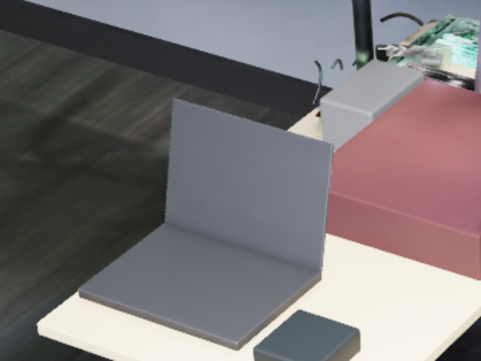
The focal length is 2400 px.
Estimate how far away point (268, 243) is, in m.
3.977
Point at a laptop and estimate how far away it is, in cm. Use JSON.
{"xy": [215, 224], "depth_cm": 402.1}
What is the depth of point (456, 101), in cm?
425.8
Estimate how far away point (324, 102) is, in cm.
424.7
